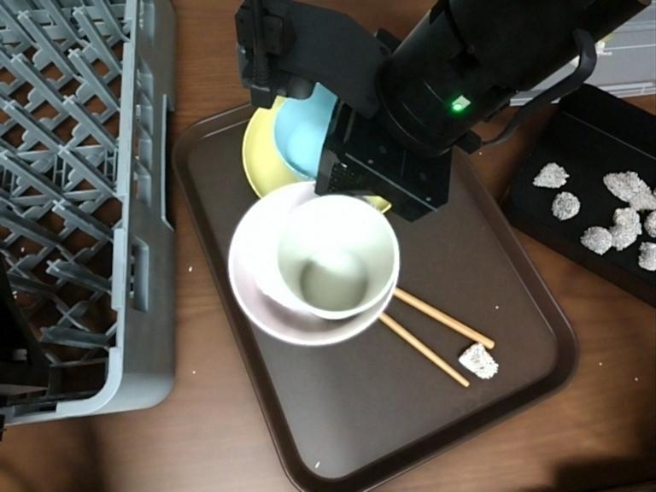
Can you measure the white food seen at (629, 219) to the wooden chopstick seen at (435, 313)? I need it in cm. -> That's roughly 23.8 cm.
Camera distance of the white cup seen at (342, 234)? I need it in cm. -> 29.4 cm, roughly.
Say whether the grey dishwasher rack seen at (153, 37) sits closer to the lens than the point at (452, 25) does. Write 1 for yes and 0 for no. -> 0
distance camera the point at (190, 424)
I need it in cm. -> It's roughly 36.4 cm from the lens.
